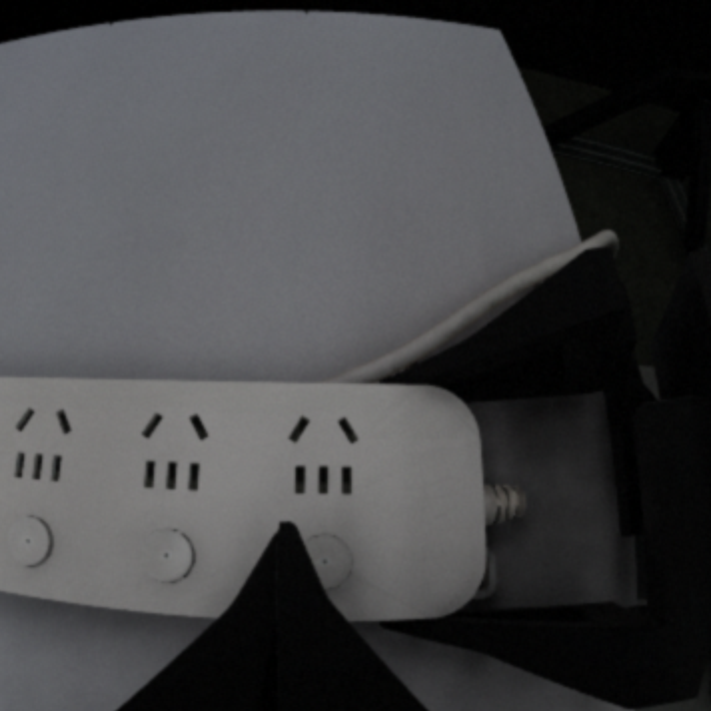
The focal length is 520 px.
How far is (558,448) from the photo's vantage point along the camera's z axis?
0.184m

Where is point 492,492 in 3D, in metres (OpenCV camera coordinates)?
(0.042, 0.041, 0.152)

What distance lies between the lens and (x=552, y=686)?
0.150 meters

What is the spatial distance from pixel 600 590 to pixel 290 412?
0.427 feet

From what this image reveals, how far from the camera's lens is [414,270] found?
20.6 cm

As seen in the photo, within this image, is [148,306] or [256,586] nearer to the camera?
[256,586]

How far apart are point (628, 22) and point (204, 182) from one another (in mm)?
1488

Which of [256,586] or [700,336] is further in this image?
[700,336]

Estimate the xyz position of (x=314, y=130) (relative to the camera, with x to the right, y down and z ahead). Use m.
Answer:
(-0.017, -0.106, 0.232)

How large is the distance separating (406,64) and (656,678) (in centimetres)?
29.1

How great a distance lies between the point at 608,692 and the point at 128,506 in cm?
13.1

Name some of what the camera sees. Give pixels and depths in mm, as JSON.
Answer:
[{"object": "white power strip", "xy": [172, 506], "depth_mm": 132}]

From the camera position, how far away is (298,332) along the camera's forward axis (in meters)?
0.190

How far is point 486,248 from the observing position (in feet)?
0.705

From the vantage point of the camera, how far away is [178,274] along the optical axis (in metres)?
0.194

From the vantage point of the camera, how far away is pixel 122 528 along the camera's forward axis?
127mm

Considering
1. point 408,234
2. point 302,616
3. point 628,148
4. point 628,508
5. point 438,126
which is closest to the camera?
point 302,616

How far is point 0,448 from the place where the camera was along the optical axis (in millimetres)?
130
